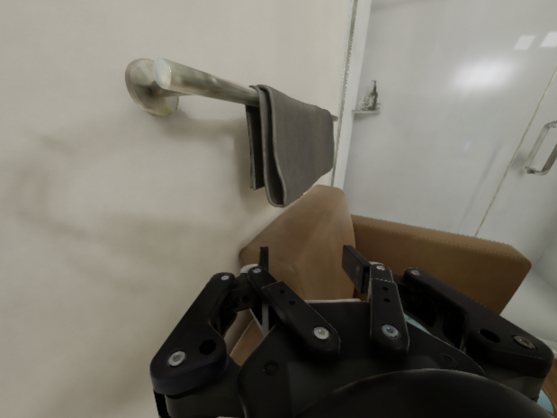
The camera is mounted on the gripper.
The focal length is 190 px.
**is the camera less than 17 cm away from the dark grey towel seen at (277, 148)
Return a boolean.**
False

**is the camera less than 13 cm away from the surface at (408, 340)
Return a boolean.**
True

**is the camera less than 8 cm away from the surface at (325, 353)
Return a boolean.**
True

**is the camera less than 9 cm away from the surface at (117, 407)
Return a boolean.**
False

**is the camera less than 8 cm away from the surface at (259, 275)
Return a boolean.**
False

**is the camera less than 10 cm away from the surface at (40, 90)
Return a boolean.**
False

